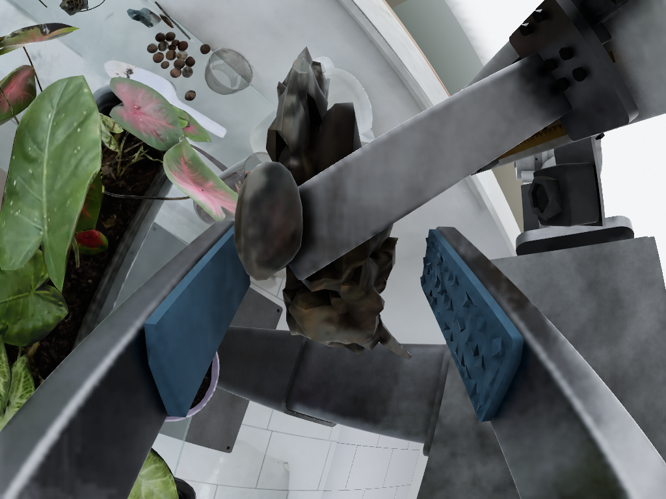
whats closer to the camera the small plant @ column 75, row 6 or the small clear glass bowl @ column 229, row 76
Answer:
The small plant, I think.
Given 30 cm, is the irregular grey scrap @ column 142, row 15 nearer the camera than that? Yes or no?
Answer:
no
Determine the distance from the small plant @ column 75, row 6 to the small clear glass bowl @ column 229, row 76.
Answer:
They're about 36.4 cm apart.
Any idea how far point column 579, row 320 is from the irregular grey scrap @ column 142, row 15?
Answer:
roughly 82.7 cm
